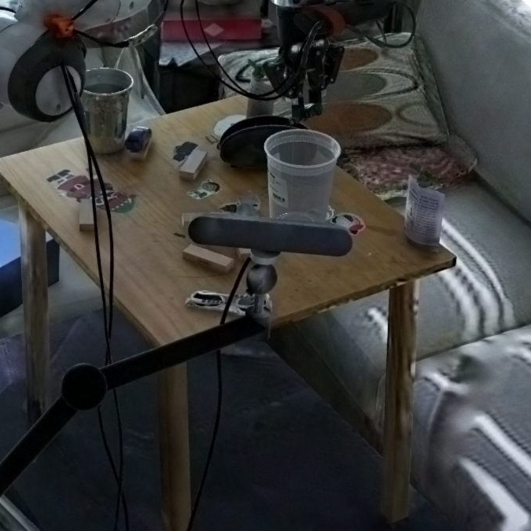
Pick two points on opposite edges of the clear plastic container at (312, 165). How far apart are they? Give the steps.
True size ≈ 10.0 cm
Edges: (267, 171), (333, 177)
Size in the image = √((333 − 267)² + (177 − 171)²) = 66 px
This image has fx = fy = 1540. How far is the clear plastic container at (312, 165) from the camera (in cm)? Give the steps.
Depth = focal length × true size ÷ size in the image = 1540 × 10.0 ÷ 66 = 233.3 cm
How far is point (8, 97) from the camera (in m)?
1.966
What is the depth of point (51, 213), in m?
2.447
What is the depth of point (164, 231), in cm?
240.4
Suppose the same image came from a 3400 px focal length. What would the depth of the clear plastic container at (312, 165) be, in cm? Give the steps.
Depth = focal length × true size ÷ size in the image = 3400 × 10.0 ÷ 66 = 515.2 cm
